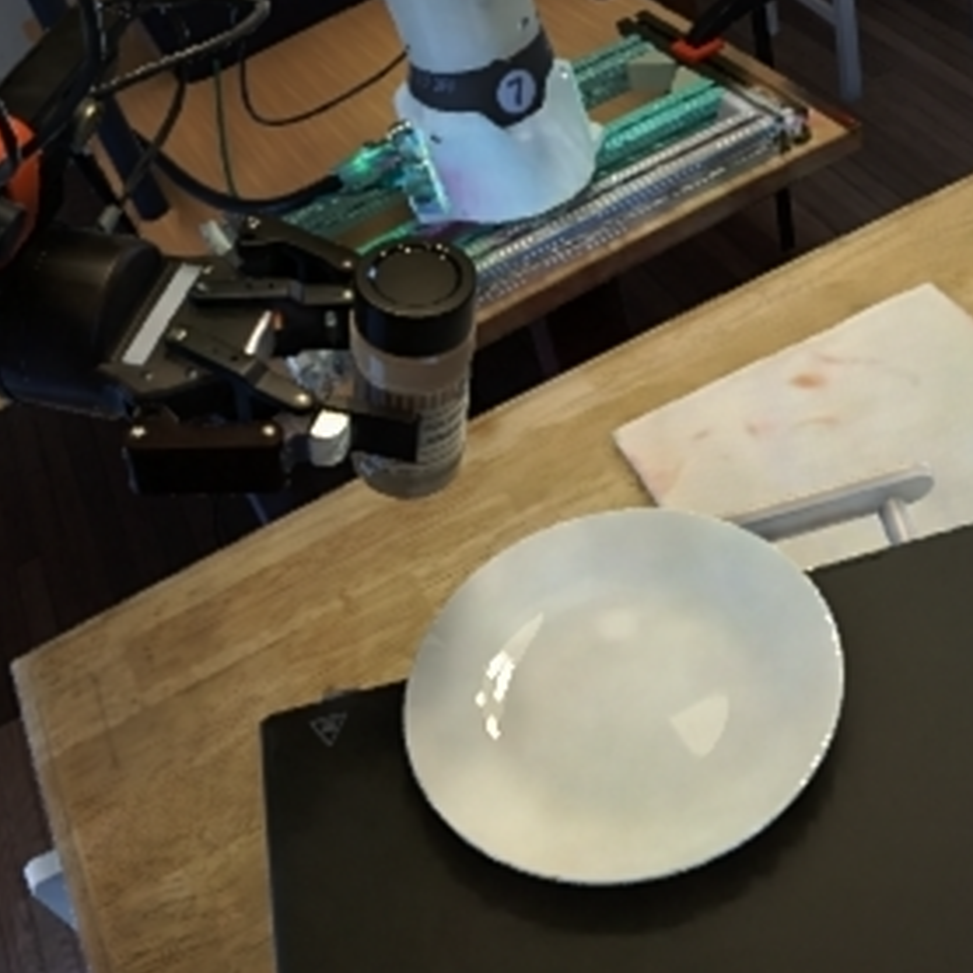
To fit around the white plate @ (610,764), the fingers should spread 17.1 cm.
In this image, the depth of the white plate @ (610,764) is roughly 48.7 cm.
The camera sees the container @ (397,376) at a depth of 45.2 cm.
